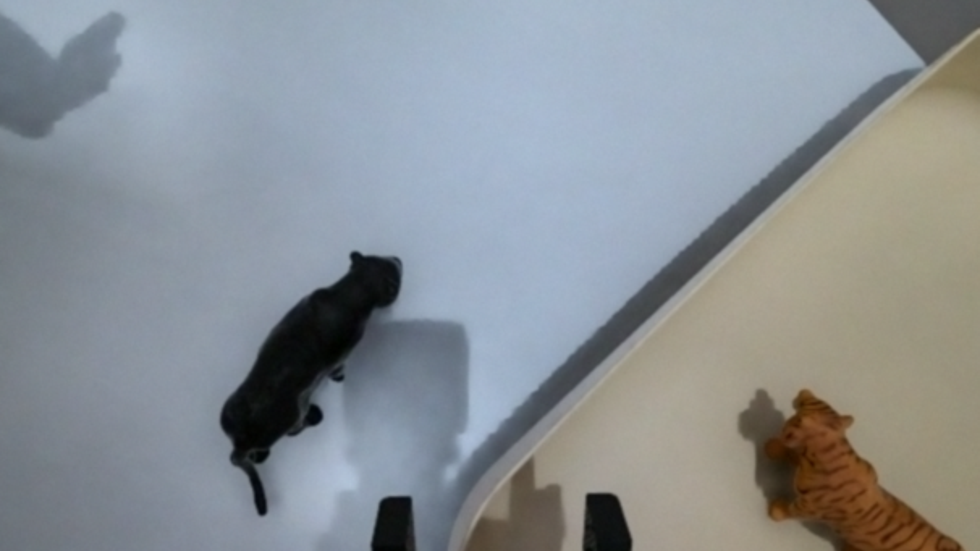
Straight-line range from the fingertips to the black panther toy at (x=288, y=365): 9 centimetres.
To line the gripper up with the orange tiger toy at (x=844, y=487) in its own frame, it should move 13 centimetres right and 3 centimetres down.
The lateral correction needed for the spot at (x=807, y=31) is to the right.
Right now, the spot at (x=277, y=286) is 16 centimetres from the gripper tips.
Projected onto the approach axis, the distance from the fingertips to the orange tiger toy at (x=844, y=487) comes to 6 centimetres.
